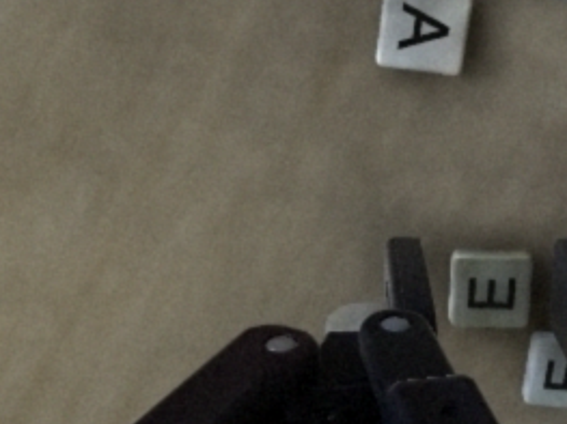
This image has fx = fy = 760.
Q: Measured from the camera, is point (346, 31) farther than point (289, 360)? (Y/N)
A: Y
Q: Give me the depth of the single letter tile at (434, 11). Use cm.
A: 15.5
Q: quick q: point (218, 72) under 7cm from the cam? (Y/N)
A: N
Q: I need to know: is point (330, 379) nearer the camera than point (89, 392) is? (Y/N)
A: Y
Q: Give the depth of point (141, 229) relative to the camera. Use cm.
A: 18.7
